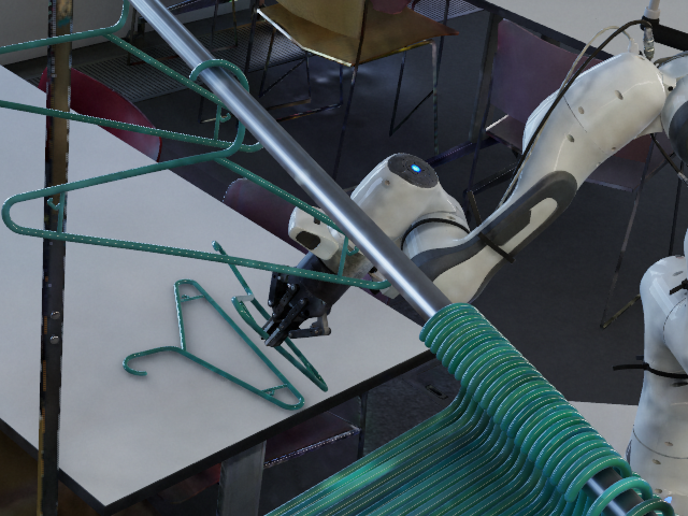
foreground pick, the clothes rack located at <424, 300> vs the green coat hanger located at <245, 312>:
the clothes rack
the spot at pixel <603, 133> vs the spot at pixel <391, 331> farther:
the spot at pixel <391, 331>
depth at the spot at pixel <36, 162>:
3.2 meters
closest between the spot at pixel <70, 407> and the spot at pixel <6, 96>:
the spot at pixel <70, 407>
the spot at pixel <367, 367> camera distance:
2.7 meters
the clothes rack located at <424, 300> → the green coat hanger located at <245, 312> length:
0.9 meters
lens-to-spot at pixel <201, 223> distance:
3.0 meters
